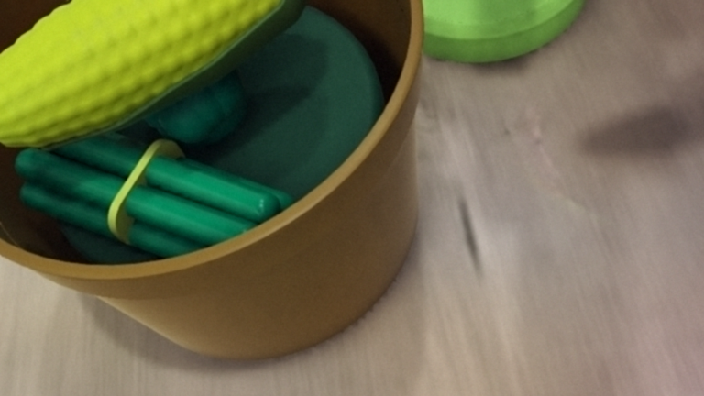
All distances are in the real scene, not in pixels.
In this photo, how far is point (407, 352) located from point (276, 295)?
0.207 ft

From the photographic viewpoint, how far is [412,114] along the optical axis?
0.572 ft

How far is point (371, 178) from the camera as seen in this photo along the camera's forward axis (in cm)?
16.5

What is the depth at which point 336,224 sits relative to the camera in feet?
0.54

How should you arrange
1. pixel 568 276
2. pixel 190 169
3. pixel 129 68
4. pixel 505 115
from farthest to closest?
1. pixel 505 115
2. pixel 568 276
3. pixel 190 169
4. pixel 129 68

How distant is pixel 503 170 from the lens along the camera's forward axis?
10.03 inches

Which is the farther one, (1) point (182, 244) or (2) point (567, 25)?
(2) point (567, 25)

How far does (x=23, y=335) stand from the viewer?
0.26 meters

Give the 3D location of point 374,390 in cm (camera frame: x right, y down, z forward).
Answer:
(0.7, 6.2, 22.3)

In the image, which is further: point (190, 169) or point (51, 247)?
point (51, 247)

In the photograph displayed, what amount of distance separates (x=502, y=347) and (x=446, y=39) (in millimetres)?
122

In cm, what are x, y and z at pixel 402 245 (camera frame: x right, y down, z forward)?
(1.7, 1.6, 22.8)

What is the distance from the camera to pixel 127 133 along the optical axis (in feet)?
0.70

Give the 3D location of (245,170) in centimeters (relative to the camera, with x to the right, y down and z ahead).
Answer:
(-3.1, -0.8, 20.0)

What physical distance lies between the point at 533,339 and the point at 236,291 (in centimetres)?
10.2

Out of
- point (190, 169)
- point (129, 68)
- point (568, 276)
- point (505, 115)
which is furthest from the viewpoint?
point (505, 115)

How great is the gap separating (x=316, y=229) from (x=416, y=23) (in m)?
0.06

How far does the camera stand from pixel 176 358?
0.788ft

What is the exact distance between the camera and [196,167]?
7.24 inches

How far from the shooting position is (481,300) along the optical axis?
0.760 feet

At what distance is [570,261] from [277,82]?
0.11 metres

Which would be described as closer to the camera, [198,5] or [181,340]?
[198,5]
